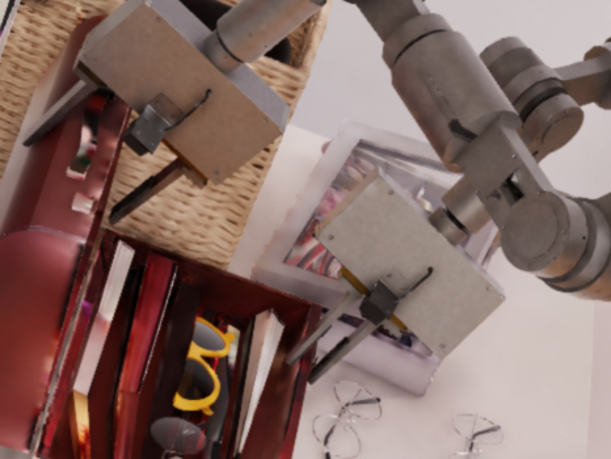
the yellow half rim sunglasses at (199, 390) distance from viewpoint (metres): 3.1
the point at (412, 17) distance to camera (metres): 2.8
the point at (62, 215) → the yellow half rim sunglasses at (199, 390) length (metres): 0.3
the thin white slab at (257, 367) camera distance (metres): 3.1
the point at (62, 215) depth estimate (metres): 2.8
